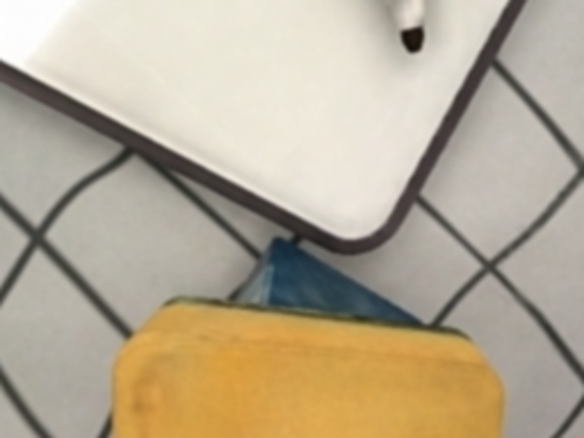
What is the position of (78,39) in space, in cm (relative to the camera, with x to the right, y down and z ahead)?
(-5.0, -4.1, 19.0)

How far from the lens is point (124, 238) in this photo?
0.199 metres

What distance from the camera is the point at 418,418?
14.3 cm

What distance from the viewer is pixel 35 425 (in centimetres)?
20.3

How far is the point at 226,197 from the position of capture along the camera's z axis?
19.7 cm

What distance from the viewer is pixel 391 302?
215mm

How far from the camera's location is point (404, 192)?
0.668 feet

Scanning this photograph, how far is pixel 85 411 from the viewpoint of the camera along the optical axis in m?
0.203

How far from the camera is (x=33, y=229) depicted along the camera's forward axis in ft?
0.647

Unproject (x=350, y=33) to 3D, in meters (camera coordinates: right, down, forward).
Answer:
(0.014, -0.044, 0.199)

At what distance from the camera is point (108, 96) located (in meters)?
0.192

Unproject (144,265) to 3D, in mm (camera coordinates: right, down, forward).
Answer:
(-39, 13, 200)

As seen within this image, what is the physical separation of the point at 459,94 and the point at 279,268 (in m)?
0.064
